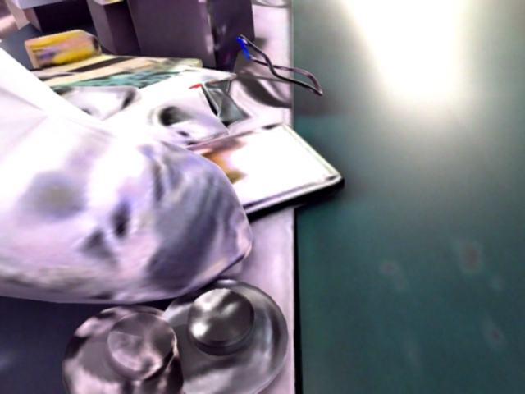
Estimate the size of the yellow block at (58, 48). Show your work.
Physical size ≈ 7.0 cm
Endpoints: (28, 55), (98, 41)
Apparent size = √((98 - 28)² + (55 - 41)²) = 71 px
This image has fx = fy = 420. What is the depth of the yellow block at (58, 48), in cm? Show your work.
Depth = focal length × physical size / apparent size = 420 × 7.0 / 71 = 41.4 cm
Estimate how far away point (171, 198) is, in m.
0.195
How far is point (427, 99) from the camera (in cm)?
34.7
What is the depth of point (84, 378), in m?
0.144
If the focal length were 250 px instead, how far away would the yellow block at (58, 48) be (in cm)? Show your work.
Depth = focal length × physical size / apparent size = 250 × 7.0 / 71 = 24.6 cm
